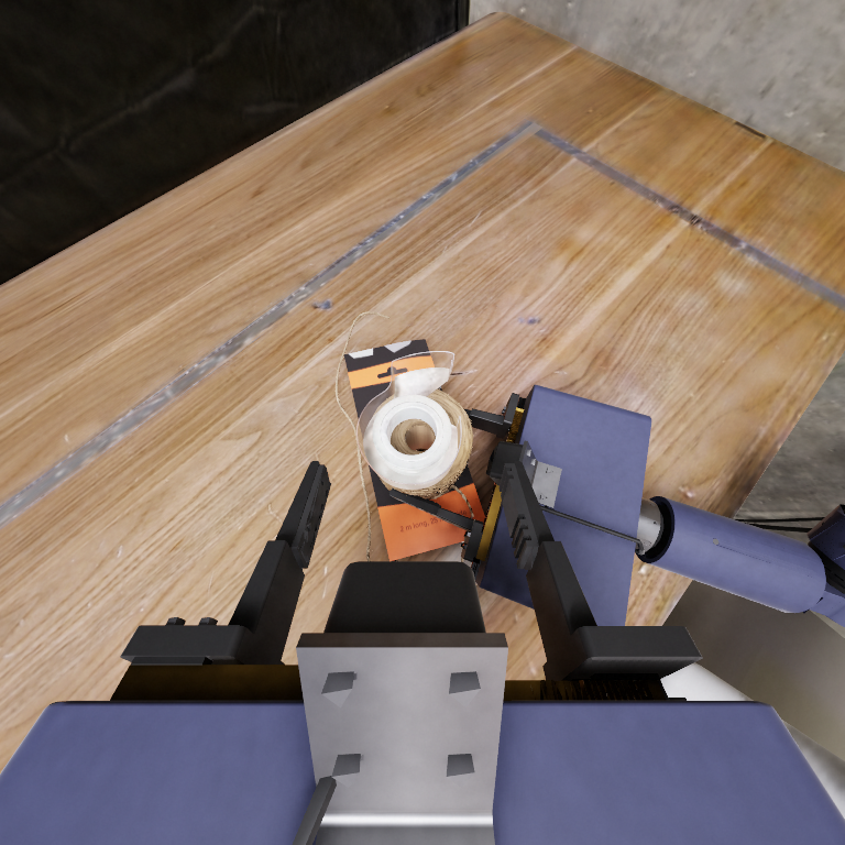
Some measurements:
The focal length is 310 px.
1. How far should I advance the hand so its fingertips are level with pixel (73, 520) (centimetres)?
7.1 centimetres.
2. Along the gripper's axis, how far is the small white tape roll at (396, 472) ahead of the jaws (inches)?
1.4 inches.
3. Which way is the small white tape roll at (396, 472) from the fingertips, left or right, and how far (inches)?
Left 0.5 inches.
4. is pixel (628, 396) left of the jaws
Nope.
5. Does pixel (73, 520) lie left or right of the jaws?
Left.
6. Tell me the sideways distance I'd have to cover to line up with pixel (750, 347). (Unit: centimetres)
Right 35.9 centimetres.
